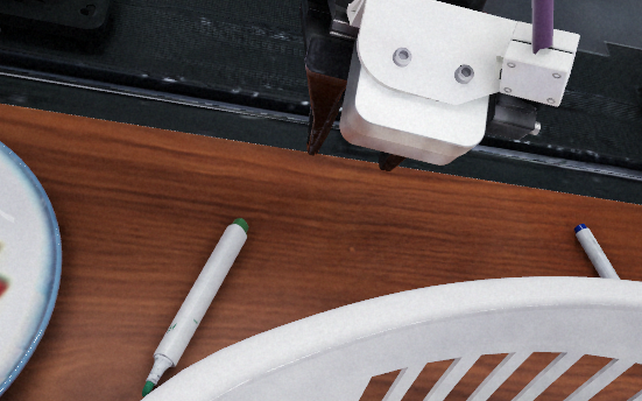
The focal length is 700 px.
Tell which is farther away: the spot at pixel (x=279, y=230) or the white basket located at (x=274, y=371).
spot at pixel (x=279, y=230)
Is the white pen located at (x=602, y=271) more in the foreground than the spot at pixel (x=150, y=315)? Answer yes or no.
no
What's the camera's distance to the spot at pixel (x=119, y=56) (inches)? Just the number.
18.0
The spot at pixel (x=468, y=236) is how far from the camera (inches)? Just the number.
17.6
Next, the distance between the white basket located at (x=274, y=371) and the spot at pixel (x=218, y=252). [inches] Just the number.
7.6
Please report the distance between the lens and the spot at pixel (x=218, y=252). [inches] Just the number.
15.2
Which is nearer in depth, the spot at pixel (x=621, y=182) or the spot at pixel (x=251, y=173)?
spot at pixel (x=251, y=173)
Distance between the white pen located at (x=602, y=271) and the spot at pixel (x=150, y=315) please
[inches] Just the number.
11.2
